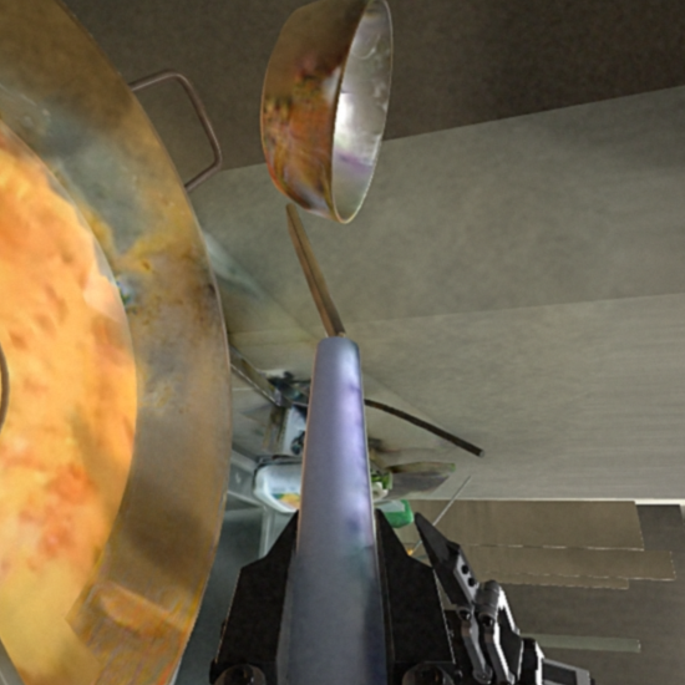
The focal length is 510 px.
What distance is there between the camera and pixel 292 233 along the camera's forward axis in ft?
0.723

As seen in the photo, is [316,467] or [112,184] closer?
[316,467]

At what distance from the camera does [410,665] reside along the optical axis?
103mm

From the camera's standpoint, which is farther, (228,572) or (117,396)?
(228,572)

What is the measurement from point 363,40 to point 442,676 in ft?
0.963

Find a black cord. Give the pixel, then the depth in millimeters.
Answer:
[476, 452], 485 millimeters

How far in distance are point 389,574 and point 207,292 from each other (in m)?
0.420

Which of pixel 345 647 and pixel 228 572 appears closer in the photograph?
pixel 345 647

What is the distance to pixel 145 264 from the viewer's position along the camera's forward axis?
47.7cm

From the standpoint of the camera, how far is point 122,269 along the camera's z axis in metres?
0.469

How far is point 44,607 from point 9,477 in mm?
96

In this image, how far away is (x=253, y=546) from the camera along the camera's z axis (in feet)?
3.195

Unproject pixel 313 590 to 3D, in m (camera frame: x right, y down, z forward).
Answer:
(-0.007, 0.060, 0.125)

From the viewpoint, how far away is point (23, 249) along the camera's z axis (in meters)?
0.392

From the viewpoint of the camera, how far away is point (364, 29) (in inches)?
10.67

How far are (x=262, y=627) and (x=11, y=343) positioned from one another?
35.0 centimetres

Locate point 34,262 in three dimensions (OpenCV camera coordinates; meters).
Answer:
(-0.242, -0.063, 0.401)

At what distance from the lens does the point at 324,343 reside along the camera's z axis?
6.83 inches
